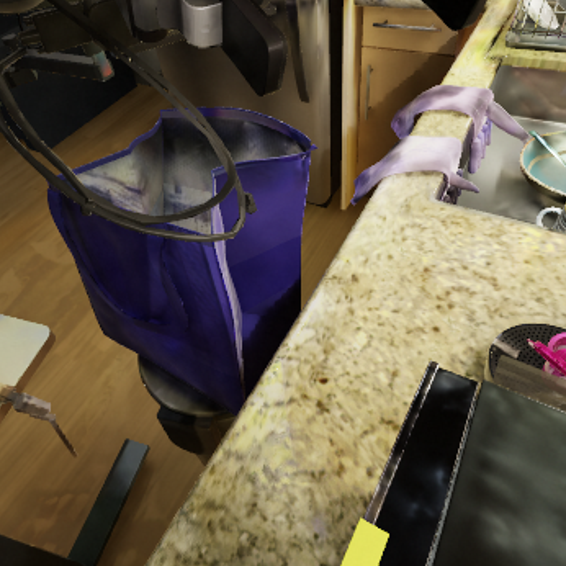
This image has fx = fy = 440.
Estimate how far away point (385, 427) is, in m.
0.480
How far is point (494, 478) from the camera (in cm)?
18.2
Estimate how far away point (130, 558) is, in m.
1.186
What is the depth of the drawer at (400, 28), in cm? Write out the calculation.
Actual size ≈ 28.6 cm
Endpoints: (363, 24), (457, 34)
Size in pixels = √((457 - 363)² + (34 - 24)²) = 95 px
Depth = focal length · actual size / size in pixels = 440 · 28.6 / 95 = 132.5 cm
